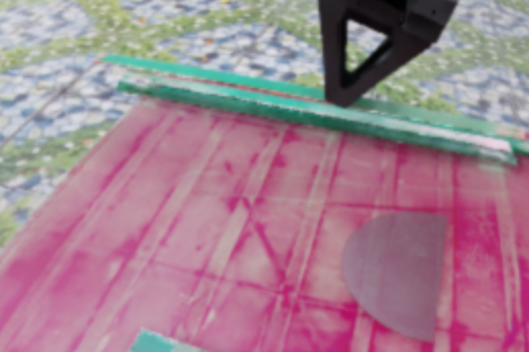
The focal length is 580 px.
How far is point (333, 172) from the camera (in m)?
0.37
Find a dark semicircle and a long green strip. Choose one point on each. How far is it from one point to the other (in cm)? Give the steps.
Dark semicircle: at (378, 265), depth ≈ 30.5 cm
Long green strip: at (211, 74), depth ≈ 37.4 cm
Gap in the image plane ≈ 15.2 cm
Depth gap = 37.4 − 30.5 = 6.9 cm
Total distance = √(gap in the image plane² + depth gap²) = √(15.2² + 6.9²) = 16.7 cm
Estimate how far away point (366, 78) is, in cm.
33.9
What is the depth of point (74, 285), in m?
0.27
